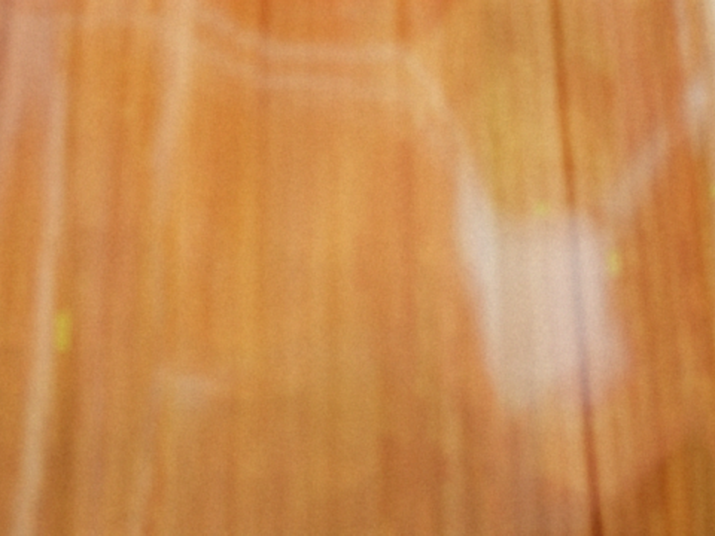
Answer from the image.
**Question:** Estimate the distance from the camera to point (496, 378). Reply in plain English.
**Answer:** 0.074 m, roughly.

**Question:** How much distance separates the camera from point (452, 3)? Reply in plain English.
**Answer:** Estimated at 0.080 m.

**Question:** Along the viewing direction, how far away is point (90, 82)? Reply in plain English.
**Answer:** Looks like 0.077 m.

**Question:** Depth reading at point (155, 45)? Reply in plain English.
**Answer:** Looks like 0.078 m.

**Question:** Could you work out the distance between point (684, 518) and point (452, 3)? Reply in plain English.
**Answer:** Estimated: 0.040 m.

**Question:** What's the depth of point (684, 518) in this frame? Reply in plain English.
**Answer:** Point (684, 518) sits about 0.074 m away.

**Question:** Distance, point (326, 128) to point (155, 45)? Reply in plain English.
**Answer:** approx 0.014 m

